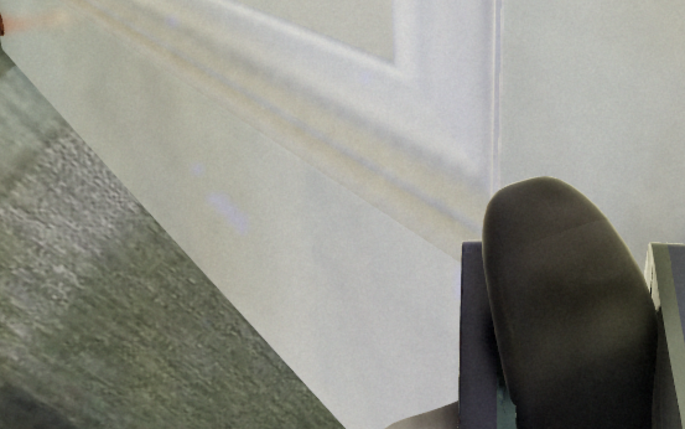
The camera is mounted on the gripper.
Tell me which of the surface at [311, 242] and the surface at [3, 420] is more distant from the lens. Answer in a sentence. Between the surface at [311, 242] and the surface at [3, 420], the greater distance from the camera belongs to the surface at [3, 420].
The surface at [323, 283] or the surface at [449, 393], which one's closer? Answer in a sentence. From the camera's viewpoint, the closer of the surface at [449, 393] and the surface at [323, 283] is the surface at [449, 393].
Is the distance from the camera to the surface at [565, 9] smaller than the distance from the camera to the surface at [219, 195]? yes
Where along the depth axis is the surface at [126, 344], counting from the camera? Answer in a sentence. The z-distance from the camera to the surface at [126, 344] is 1114 mm.
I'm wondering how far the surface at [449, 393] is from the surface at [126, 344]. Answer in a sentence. A string stretched from the surface at [126, 344] to the surface at [449, 393] would measure 923 mm.
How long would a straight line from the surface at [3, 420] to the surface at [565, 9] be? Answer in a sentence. The estimated distance from the surface at [565, 9] to the surface at [3, 420] is 1045 mm.
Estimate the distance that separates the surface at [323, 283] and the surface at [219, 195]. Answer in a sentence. The 3D distance between the surface at [323, 283] and the surface at [219, 195] comes to 101 mm.
